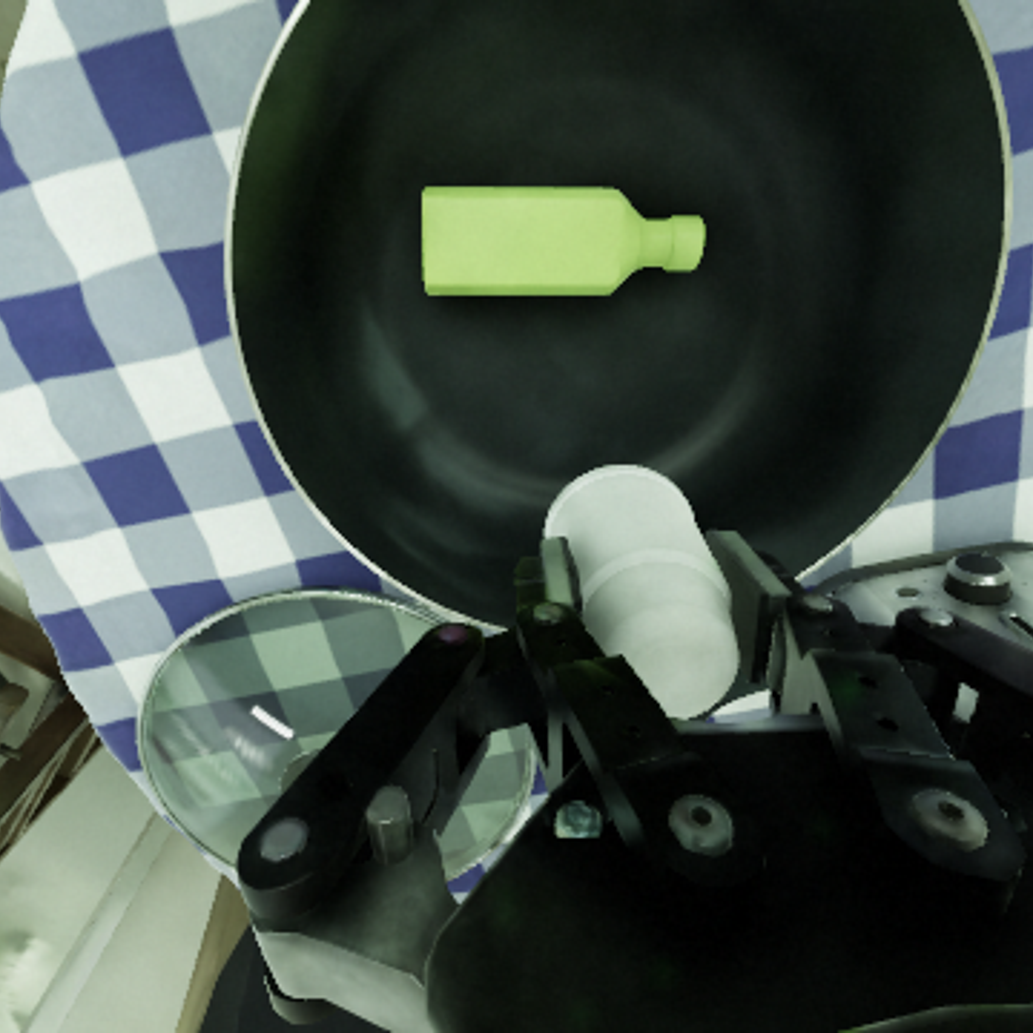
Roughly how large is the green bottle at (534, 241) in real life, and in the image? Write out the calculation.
Physical size ~ 11.7 cm
Opposite edges: (421, 241), (702, 241)
Size in pixels = 702 - 421 = 281 px
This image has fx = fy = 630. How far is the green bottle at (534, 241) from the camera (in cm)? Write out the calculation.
Depth = focal length * physical size / size in pixels = 630 * 11.7 / 281 = 26.2 cm
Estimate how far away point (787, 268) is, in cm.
28.6
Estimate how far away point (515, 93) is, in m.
0.263
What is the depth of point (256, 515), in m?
0.341
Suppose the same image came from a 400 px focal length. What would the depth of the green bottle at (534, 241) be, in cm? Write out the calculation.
Depth = focal length * physical size / size in pixels = 400 * 11.7 / 281 = 16.7 cm
